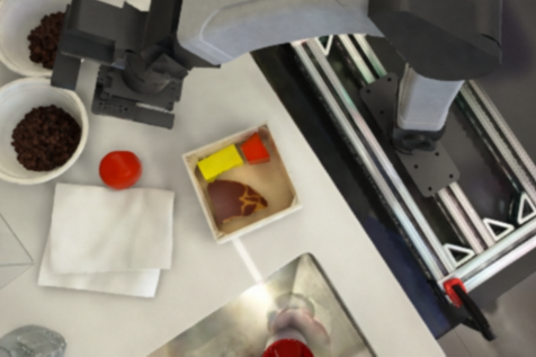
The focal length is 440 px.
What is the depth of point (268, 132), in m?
0.643
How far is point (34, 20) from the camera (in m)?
0.700
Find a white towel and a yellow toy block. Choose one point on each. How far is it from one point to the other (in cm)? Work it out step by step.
White towel: at (106, 222), depth ≈ 63.7 cm
Yellow toy block: at (225, 162), depth ≈ 65.0 cm
Gap in the image plane ≈ 18.9 cm
Depth gap = 65.0 − 63.7 = 1.3 cm
Straight-line distance = √(gap in the image plane² + depth gap²) = √(18.9² + 1.3²) = 18.9 cm
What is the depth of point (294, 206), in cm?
61.4
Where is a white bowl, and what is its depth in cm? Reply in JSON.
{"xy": [26, 94], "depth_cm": 65.0}
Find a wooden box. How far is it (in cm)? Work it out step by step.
Location: (282, 186)
Edges: (225, 137), (260, 226)
Apparent size = √((260 − 225)² + (226 − 137)²) = 96 px
True size ≈ 13.4 cm
Distance from the camera = focal length × true size ÷ apparent size = 440 × 13.4 ÷ 96 = 61.4 cm
